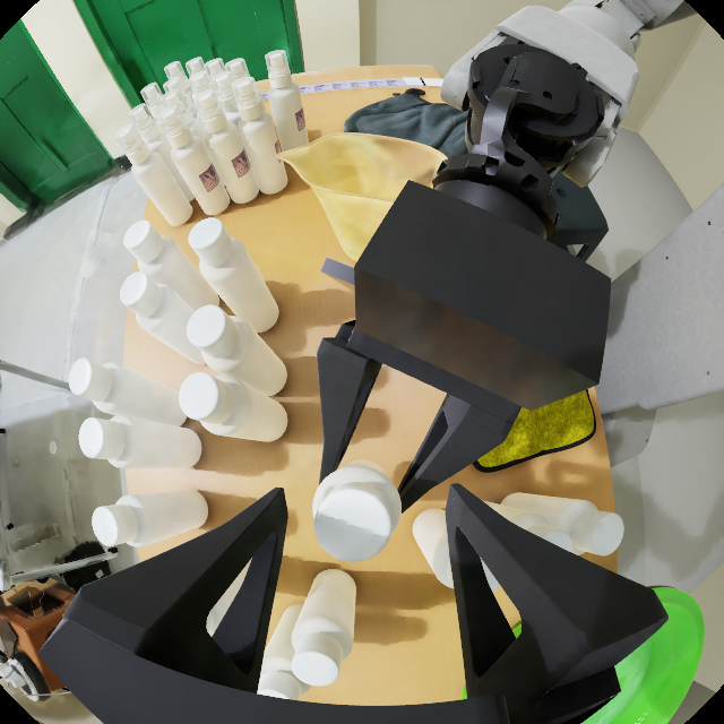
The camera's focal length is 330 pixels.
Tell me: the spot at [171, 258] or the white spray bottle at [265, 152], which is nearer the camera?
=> Should be the spot at [171, 258].
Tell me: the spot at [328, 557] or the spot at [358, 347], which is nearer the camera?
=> Should be the spot at [358, 347].
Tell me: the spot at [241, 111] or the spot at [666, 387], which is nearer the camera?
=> Should be the spot at [241, 111].
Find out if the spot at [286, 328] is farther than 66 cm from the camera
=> No
